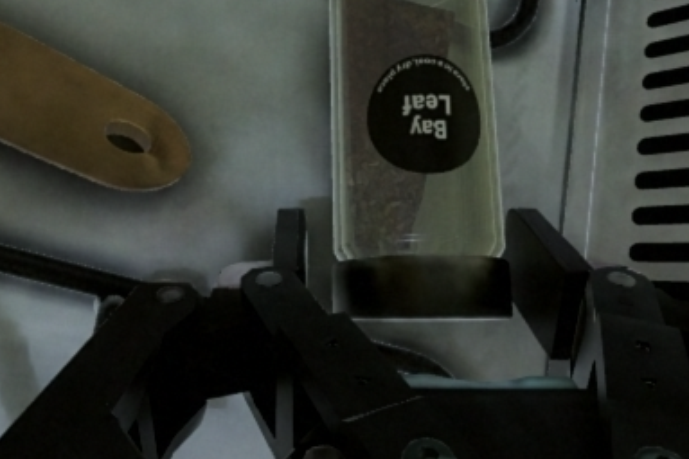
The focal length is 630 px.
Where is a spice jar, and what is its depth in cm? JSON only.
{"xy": [414, 177], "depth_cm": 14.4}
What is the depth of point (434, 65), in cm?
14.9
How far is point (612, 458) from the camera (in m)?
0.072
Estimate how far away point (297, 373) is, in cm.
9.4
